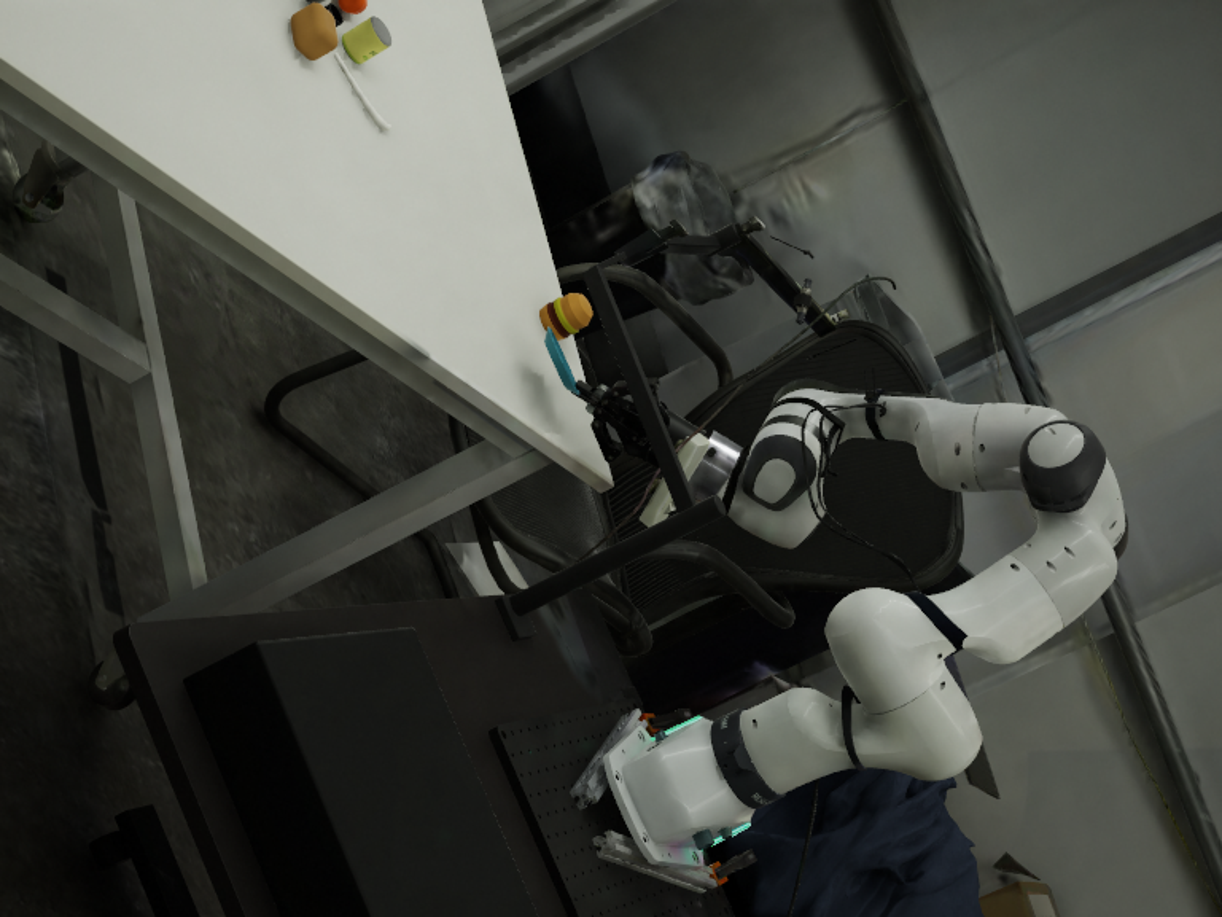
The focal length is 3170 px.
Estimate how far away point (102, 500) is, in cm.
467.8
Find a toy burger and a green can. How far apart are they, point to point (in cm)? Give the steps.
Toy burger: at (562, 316), depth ~ 421.6 cm
Green can: at (373, 34), depth ~ 402.7 cm
Gap in the image plane ~ 42.3 cm
Depth gap = 421.6 - 402.7 = 18.9 cm
Total distance = sqrt(gap in the image plane**2 + depth gap**2) = sqrt(42.3**2 + 18.9**2) = 46.3 cm
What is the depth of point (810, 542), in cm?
509.5
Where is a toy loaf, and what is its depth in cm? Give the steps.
Pixel: (309, 40)
Edges: (309, 5), (318, 58)
Size in the image = sqrt((318 - 309)**2 + (58 - 5)**2) = 54 px
Real size ~ 6.7 cm
Distance from the camera = focal length * real size / size in the image = 3170 * 6.7 / 54 = 393.3 cm
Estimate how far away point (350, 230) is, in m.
3.796
